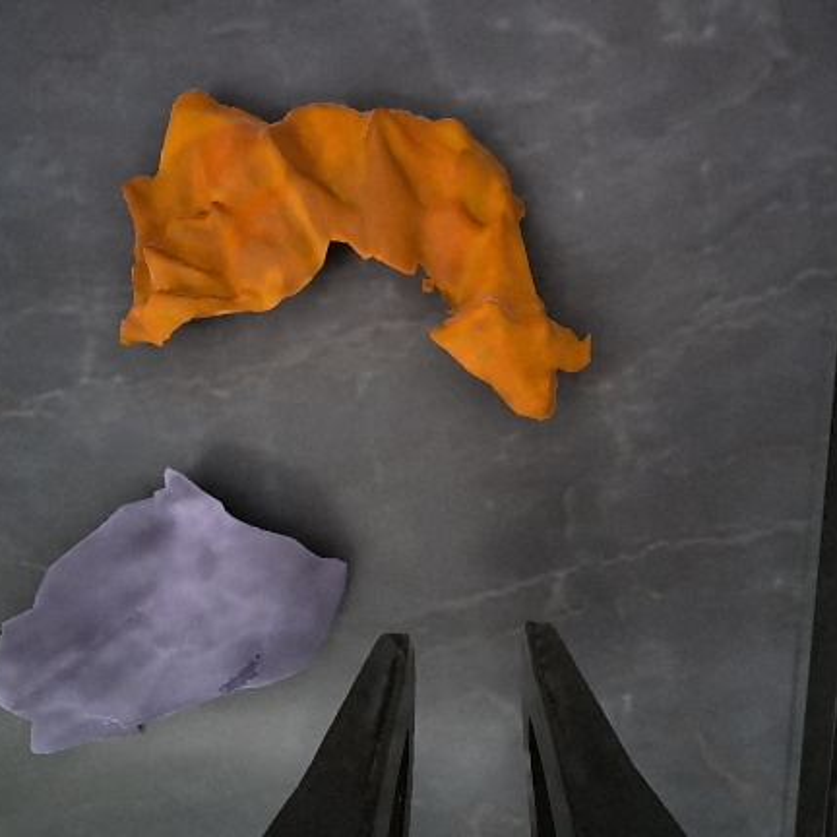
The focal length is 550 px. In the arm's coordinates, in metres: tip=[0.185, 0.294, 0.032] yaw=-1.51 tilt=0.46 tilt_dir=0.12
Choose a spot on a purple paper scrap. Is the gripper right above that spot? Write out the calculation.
Purple paper scrap: pixel (179, 646)
Where the gripper would land: (471, 601)
Offset right in the image: about -0.057 m
Offset up in the image: about -0.002 m
Image right, in the arm's axes = (cos(yaw), sin(yaw)) = (cos(-1.51), sin(-1.51)) = (0.061, -0.998)
Image up, in the arm's axes = (-sin(yaw), cos(yaw)) = (0.998, 0.061)
Move = offset right * image right + offset up * image up = -0.057 * (0.061, -0.998) + (-0.002) * (0.998, 0.061) = (-0.005, 0.057) m
Goal = tip + move = (0.185, 0.294) + (-0.005, 0.057) = (0.180, 0.351) m
Distance to move = sqrt((-0.005)^2 + 0.057^2) = 0.057 m
Lined up (within 0.02 m)? 0.057 >= 0.02, so no
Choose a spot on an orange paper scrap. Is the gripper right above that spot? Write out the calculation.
Orange paper scrap: pixel (260, 208)
Where the gripper would land: (471, 601)
Offset right in the image: about -0.040 m
Offset up in the image: about 0.083 m
Image right, in the arm's axes = (cos(yaw), sin(yaw)) = (cos(-1.51), sin(-1.51)) = (0.061, -0.998)
Image up, in the arm's axes = (-sin(yaw), cos(yaw)) = (0.998, 0.061)
Move = offset right * image right + offset up * image up = -0.040 * (0.061, -0.998) + 0.083 * (0.998, 0.061) = (0.080, 0.045) m
Goal = tip + move = (0.185, 0.294) + (0.080, 0.045) = (0.265, 0.339) m
Distance to move = sqrt(0.080^2 + 0.045^2) = 0.092 m
Lined up (within 0.02 m)? 0.092 >= 0.02, so no
